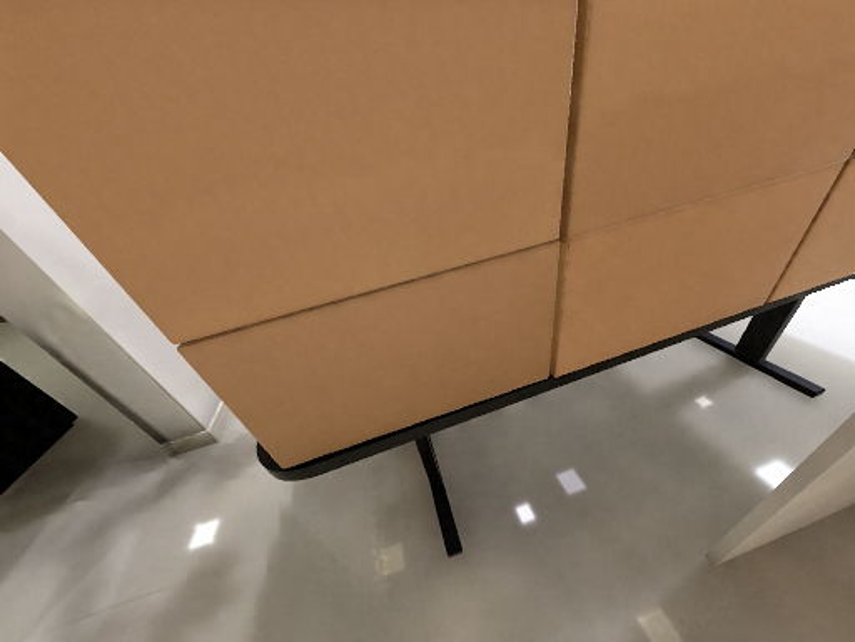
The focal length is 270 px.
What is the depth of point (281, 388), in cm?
27.3
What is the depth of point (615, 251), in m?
0.290
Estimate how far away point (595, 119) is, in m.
0.219
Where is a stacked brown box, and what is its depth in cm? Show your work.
Position in the image: (366, 387)
Edge pixels: (227, 407), (554, 316)
Apparent size = √((554 − 227)² + (407 − 316)²) = 339 px
True size ≈ 36.0 cm
Distance = focal length × true size ÷ apparent size = 270 × 36.0 ÷ 339 = 28.7 cm
